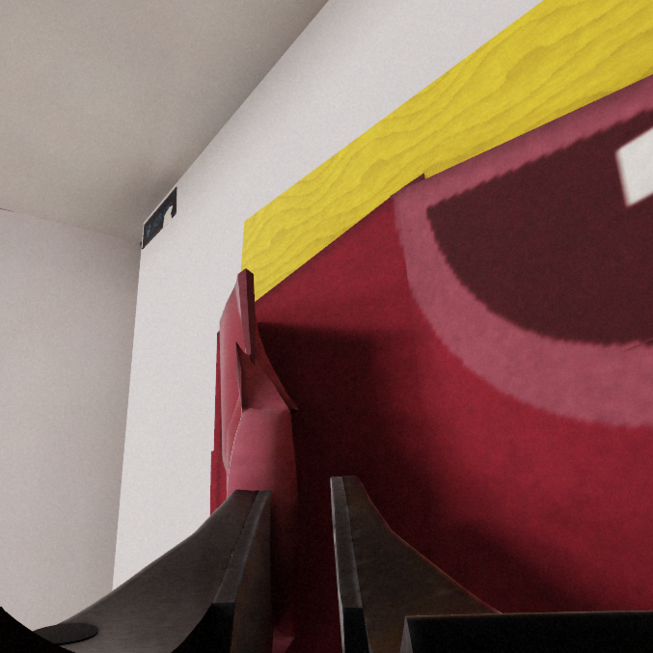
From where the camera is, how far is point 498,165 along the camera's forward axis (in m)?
0.167

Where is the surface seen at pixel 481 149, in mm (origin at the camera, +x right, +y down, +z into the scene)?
(39, -44, 180)

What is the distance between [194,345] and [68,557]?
0.301 m

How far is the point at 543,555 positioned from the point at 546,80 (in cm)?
10.3

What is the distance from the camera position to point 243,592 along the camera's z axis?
0.292 feet

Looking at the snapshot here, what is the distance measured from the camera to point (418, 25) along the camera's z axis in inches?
14.84

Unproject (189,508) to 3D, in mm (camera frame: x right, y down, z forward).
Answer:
(-104, 139, 547)

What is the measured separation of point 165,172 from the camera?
2.288ft

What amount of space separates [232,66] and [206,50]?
0.078 ft

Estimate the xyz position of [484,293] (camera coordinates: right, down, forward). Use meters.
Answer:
(0.036, -0.007, 0.164)

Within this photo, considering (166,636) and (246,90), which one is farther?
(246,90)

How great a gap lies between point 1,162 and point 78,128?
0.371 feet

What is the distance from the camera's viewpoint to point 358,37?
432 mm

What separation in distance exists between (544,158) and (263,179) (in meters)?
0.386

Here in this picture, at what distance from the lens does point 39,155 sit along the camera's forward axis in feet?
2.221

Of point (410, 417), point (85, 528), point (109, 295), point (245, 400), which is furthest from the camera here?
point (109, 295)

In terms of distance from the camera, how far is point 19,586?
703mm

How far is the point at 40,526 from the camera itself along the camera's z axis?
2.382 ft

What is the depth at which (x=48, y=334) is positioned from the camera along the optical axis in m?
0.778

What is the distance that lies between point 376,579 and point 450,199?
0.116 metres

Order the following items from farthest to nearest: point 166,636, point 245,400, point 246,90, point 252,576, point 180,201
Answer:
point 180,201 > point 246,90 > point 245,400 > point 252,576 > point 166,636

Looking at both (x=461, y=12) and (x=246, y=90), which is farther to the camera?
(x=246, y=90)

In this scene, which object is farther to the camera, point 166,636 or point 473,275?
point 473,275
